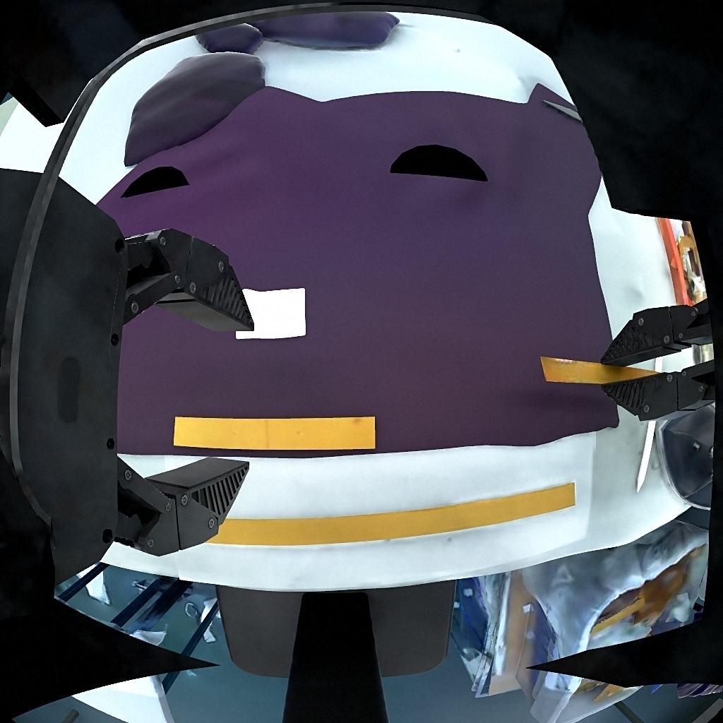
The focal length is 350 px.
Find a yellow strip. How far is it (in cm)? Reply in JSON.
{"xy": [304, 440], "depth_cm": 26.2}
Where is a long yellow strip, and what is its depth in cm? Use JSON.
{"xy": [371, 532], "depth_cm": 26.0}
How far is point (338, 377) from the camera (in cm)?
27.1
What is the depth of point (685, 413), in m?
0.149
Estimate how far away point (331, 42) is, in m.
0.302
